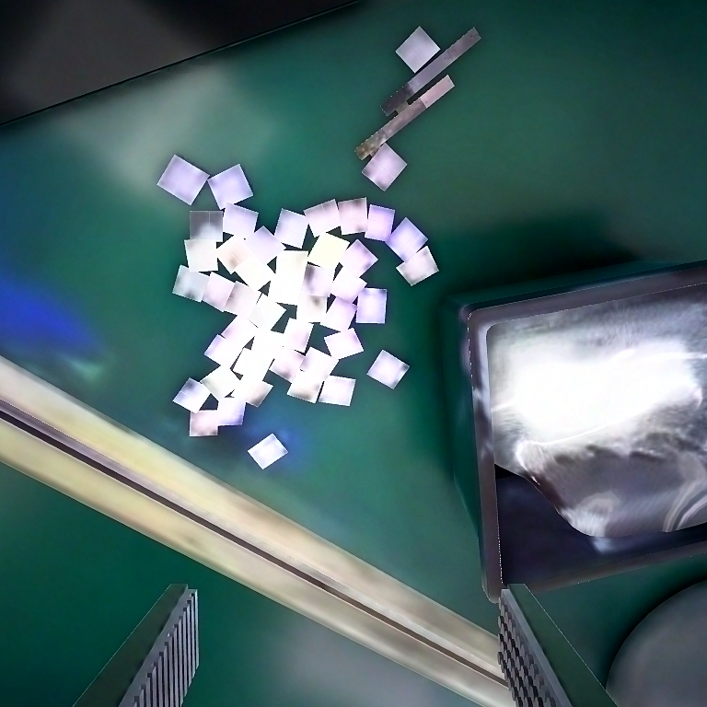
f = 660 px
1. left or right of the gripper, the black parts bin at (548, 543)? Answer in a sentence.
That's right.
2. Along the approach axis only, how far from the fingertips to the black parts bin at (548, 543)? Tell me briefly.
8.0 cm more.
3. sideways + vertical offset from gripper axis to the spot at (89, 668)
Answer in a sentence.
Adjust 12.4 cm left and 8.6 cm down.
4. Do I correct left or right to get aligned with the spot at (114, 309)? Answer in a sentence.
For the spot at (114, 309), it's left.
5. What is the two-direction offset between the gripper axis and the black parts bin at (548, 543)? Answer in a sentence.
The gripper should go 8.3 cm right and 1.2 cm down.
